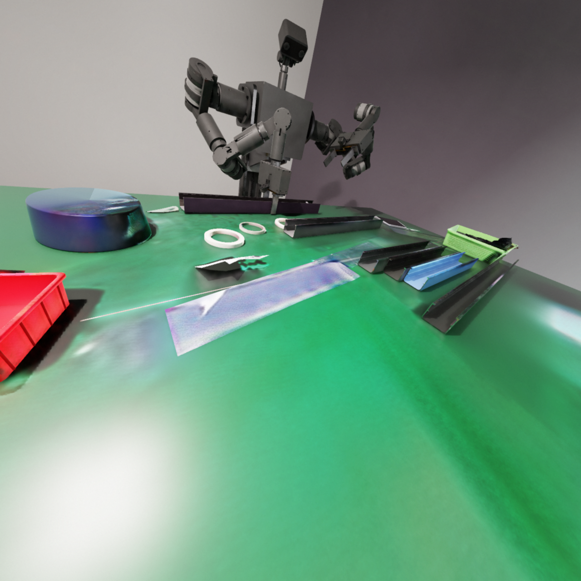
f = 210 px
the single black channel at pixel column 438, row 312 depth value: 53 centimeters
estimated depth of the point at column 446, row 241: 109 centimeters
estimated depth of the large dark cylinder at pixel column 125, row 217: 45 centimeters
